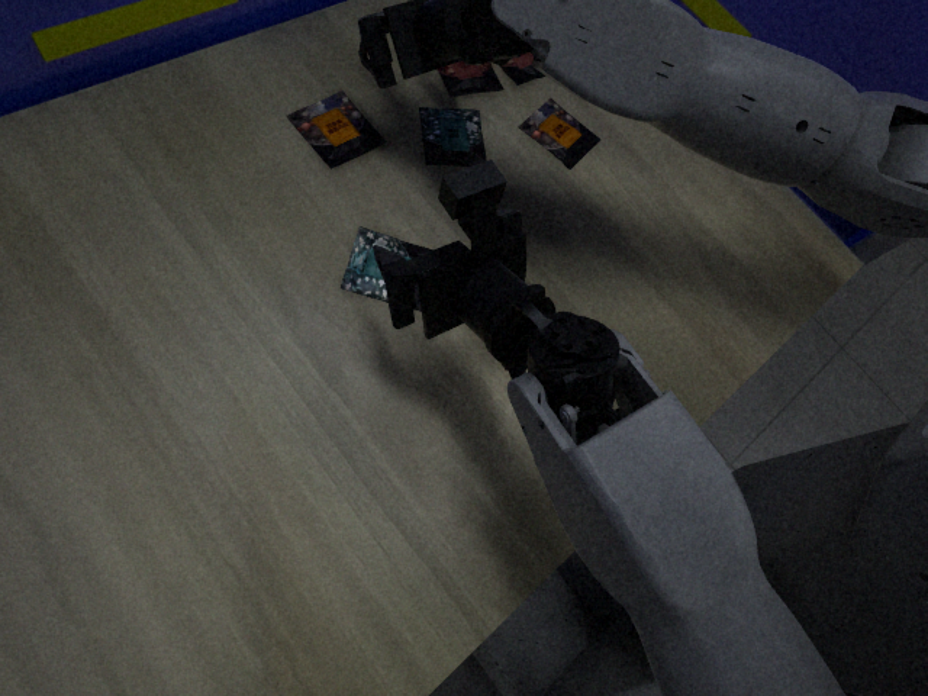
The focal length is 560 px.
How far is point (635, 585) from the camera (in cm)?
34.9
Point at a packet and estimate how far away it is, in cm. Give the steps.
Pixel: (461, 131)
Edge pixels: (422, 137), (482, 137)
Apparent size = 482 − 422 = 60 px
Physical size ≈ 7.9 cm
Distance = focal length × physical size ÷ apparent size = 560 × 7.9 ÷ 60 = 73.7 cm
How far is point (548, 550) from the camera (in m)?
0.554
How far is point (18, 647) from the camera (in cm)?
43.6
